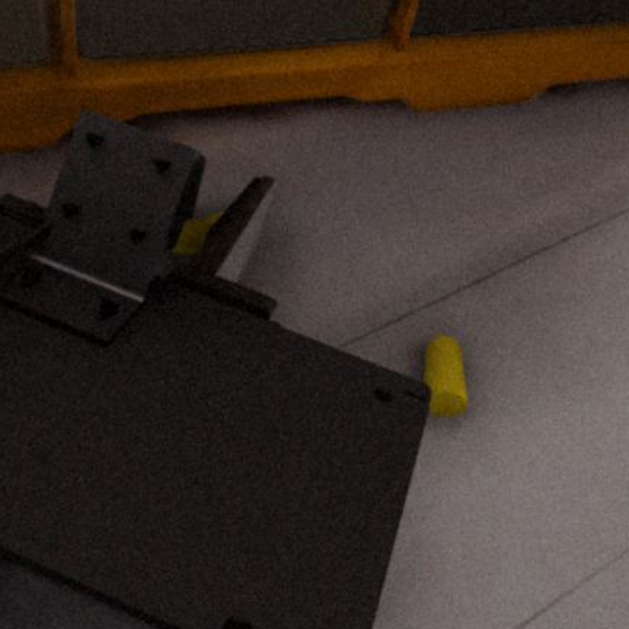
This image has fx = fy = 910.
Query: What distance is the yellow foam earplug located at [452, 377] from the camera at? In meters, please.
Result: approx. 0.268 m
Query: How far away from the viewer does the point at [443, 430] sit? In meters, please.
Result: approx. 0.272 m
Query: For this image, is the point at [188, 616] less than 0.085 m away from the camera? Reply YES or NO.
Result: NO
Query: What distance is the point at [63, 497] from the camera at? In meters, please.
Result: approx. 0.149 m
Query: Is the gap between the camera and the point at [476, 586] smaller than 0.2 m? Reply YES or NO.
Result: NO
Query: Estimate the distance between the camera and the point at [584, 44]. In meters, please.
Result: approx. 0.356 m
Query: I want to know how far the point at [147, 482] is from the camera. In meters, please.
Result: approx. 0.156 m
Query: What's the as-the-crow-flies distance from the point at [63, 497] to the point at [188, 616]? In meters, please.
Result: approx. 0.029 m
